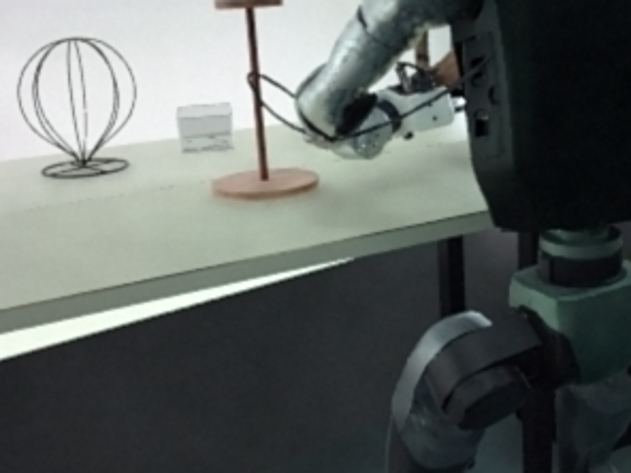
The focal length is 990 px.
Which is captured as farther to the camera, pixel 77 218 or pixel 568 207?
pixel 77 218

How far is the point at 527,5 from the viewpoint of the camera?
2.948 ft

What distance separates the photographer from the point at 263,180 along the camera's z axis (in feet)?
4.430

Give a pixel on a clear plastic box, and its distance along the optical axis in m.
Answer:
(201, 137), 1.656 m

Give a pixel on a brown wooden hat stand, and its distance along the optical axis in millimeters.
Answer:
(248, 192), 1290 millimeters

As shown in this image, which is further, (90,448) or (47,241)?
(90,448)

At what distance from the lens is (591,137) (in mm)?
941

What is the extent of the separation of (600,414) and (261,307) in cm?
104.8

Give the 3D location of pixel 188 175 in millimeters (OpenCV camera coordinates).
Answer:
(-184, -90, 1485)

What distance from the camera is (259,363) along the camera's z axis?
7.062 feet

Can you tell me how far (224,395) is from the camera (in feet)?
6.948

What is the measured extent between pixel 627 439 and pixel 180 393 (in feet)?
3.179

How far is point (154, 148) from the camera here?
173.2 centimetres

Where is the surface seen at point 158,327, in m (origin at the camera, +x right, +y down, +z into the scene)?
(-0.303, 0.176, 2.000)

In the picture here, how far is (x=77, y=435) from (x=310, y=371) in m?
0.527

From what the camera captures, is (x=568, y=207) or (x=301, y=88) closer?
(x=568, y=207)

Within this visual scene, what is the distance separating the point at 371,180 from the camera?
4.496 feet

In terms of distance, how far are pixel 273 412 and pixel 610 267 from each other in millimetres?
1323

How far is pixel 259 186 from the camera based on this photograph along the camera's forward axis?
4.329 feet
